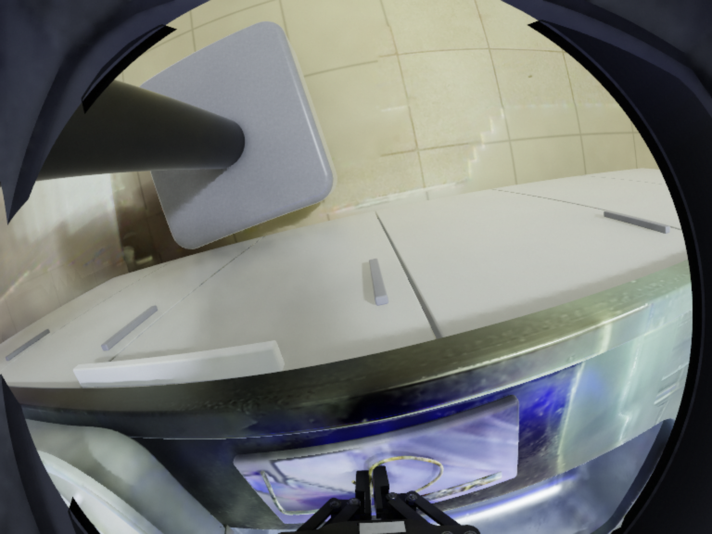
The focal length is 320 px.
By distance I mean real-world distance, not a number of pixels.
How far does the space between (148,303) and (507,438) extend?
1.829 ft

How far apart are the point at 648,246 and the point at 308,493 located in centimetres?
40.0

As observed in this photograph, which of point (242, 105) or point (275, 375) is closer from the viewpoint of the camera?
point (275, 375)

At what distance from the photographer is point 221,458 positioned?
0.587ft

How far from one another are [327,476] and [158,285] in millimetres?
625

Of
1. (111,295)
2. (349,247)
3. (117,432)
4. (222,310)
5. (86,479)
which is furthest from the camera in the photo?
(111,295)

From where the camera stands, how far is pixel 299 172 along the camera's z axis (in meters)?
0.75

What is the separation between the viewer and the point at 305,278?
1.383 feet

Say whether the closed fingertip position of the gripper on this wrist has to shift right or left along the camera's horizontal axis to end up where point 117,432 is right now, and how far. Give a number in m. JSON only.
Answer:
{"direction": "left", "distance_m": 0.173}

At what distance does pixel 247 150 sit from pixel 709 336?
2.719 ft

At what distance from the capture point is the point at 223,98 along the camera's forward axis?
691 mm

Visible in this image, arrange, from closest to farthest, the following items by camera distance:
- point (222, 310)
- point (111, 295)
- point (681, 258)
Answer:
point (681, 258) → point (222, 310) → point (111, 295)

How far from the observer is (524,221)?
0.47 m

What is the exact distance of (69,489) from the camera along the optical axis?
0.410ft

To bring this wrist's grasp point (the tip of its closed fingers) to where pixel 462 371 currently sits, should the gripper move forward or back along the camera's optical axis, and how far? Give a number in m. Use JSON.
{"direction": "back", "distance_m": 0.023}

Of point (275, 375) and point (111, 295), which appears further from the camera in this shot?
point (111, 295)

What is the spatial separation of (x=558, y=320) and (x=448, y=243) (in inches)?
11.24

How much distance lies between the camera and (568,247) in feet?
1.02

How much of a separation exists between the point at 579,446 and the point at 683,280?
14.7 cm

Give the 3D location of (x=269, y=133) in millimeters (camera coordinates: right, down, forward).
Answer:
(-210, -325, 720)

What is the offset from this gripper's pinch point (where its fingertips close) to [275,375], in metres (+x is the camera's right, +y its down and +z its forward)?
(-0.056, -0.061, 0.009)

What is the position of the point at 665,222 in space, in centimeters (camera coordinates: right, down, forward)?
(42.9, -6.1, 30.0)

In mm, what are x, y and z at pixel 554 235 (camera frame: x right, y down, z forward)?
(256, -40, 361)

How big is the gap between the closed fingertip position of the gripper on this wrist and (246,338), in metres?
0.16

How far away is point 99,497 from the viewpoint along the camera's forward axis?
0.10m

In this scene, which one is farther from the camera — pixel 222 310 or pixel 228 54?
pixel 228 54

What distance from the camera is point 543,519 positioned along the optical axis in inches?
13.90
